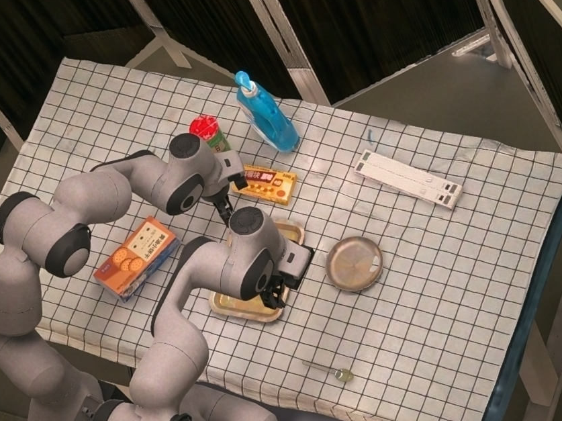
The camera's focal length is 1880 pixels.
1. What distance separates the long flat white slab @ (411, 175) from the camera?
It's roughly 4.36 m from the lens.
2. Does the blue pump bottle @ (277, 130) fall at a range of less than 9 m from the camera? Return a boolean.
True
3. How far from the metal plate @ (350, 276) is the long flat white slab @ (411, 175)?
My estimate is 0.28 m.
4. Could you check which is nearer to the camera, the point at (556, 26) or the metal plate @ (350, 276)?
The point at (556, 26) is closest.
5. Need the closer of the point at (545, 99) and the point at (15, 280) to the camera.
That's the point at (15, 280).
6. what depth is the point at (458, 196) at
Its depth is about 4.32 m.
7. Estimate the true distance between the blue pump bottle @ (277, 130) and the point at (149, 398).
roughly 1.06 m
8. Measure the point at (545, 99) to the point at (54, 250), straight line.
They're about 1.31 m apart.
